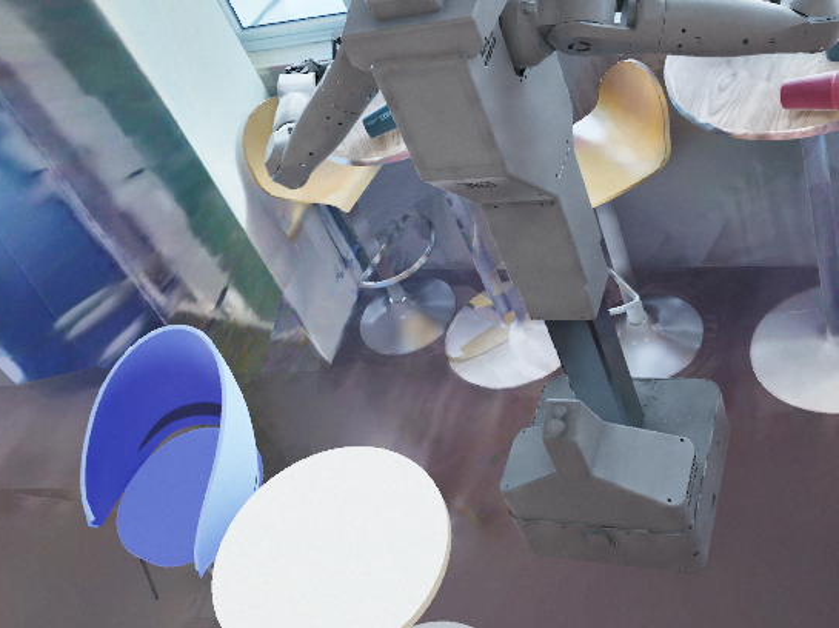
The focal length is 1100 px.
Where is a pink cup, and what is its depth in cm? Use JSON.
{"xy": [816, 88], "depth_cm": 226.2}
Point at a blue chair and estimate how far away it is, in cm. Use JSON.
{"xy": [182, 368], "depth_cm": 330.0}
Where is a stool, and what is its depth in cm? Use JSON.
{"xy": [390, 325], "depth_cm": 394.6}
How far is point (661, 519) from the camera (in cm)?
272.5
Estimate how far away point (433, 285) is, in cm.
401.7
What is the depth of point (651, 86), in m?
2.84
